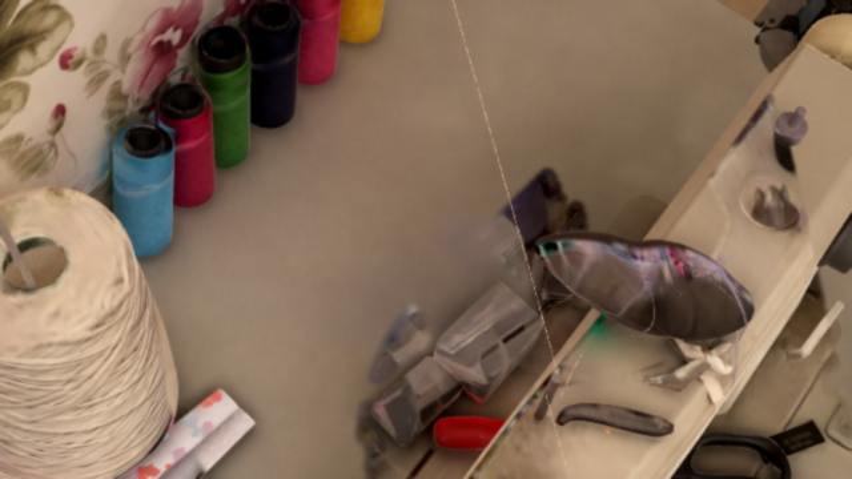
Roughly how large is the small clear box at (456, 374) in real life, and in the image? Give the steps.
Physical size ~ 12.5 cm
Endpoints: (393, 437), (527, 304)
Size in pixels = sqrt((527 - 393)**2 + (437 - 304)**2) = 189 px
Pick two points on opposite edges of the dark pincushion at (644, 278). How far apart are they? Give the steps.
Physical size ~ 9.9 cm
Endpoints: (562, 232), (736, 331)
Size in pixels = sqrt((736 - 562)**2 + (331 - 232)**2) = 200 px
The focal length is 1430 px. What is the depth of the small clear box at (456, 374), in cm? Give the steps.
Distance = focal length * physical size / size in pixels = 1430 * 12.5 / 189 = 94.6 cm
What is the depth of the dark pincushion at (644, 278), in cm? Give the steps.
Distance = focal length * physical size / size in pixels = 1430 * 9.9 / 200 = 70.8 cm
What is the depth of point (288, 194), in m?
1.00
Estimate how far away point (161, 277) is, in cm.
95.9
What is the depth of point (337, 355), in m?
0.95
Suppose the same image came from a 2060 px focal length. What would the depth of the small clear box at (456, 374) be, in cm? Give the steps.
Distance = focal length * physical size / size in pixels = 2060 * 12.5 / 189 = 136.2 cm
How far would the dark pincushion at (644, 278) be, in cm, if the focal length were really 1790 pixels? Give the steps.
Distance = focal length * physical size / size in pixels = 1790 * 9.9 / 200 = 88.6 cm
